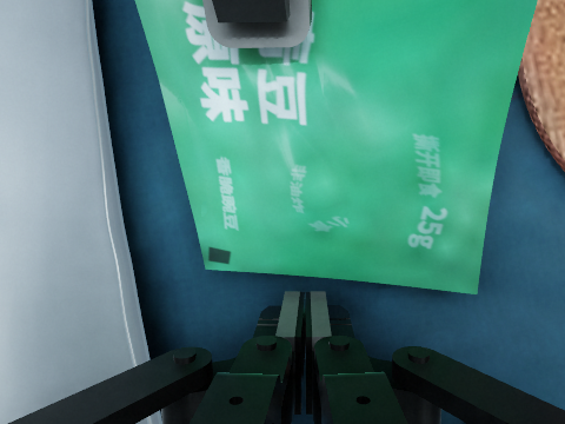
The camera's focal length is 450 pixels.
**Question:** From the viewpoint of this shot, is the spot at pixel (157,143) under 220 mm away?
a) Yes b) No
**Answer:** a

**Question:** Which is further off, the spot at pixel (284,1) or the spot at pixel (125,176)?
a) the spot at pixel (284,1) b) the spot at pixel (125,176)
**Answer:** b

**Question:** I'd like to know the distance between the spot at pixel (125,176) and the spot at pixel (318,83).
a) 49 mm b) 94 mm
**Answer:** b

